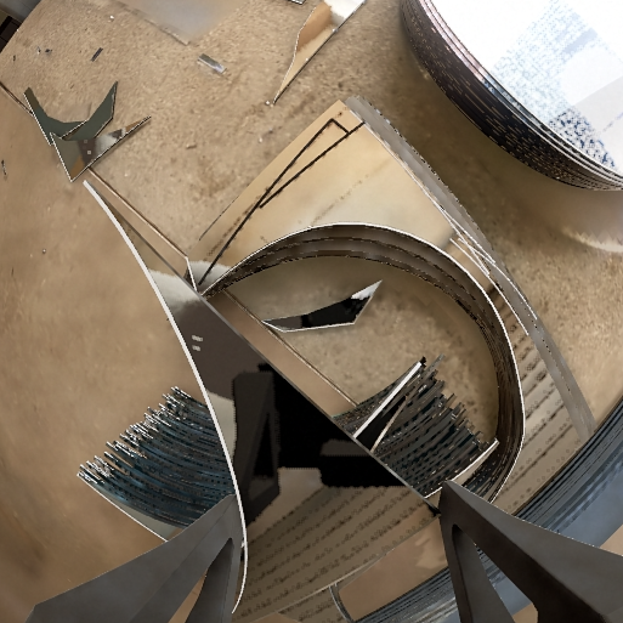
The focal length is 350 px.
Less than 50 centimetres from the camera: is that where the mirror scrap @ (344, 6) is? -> Yes
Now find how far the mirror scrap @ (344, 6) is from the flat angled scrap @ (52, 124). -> Approximately 30.6 centimetres
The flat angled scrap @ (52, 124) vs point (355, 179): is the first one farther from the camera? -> Yes
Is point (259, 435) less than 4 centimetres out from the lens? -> No
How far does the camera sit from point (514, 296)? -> Approximately 22.1 centimetres
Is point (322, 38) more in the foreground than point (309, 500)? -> No
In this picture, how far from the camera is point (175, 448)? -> Approximately 20.9 centimetres
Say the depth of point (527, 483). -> Approximately 23.4 centimetres
